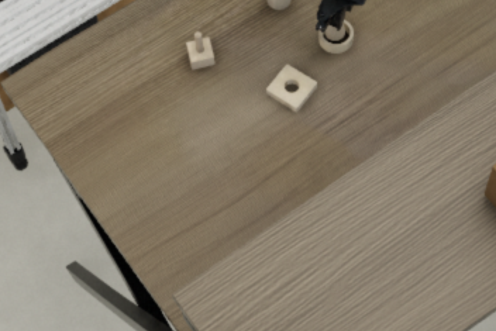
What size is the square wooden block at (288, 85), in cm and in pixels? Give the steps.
True size: about 4.6 cm
Edge pixels: (276, 77), (307, 98)
Apparent size = sqrt((307 - 276)^2 + (98 - 77)^2) = 37 px
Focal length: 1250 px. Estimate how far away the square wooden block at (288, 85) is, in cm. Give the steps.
Distance from the camera = focal length * true size / apparent size = 1250 * 4.6 / 37 = 155.4 cm
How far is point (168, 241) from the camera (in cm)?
141.9
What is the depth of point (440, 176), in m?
1.27
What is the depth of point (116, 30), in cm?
155.6
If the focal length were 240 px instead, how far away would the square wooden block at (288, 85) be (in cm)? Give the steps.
Distance from the camera = focal length * true size / apparent size = 240 * 4.6 / 37 = 29.8 cm
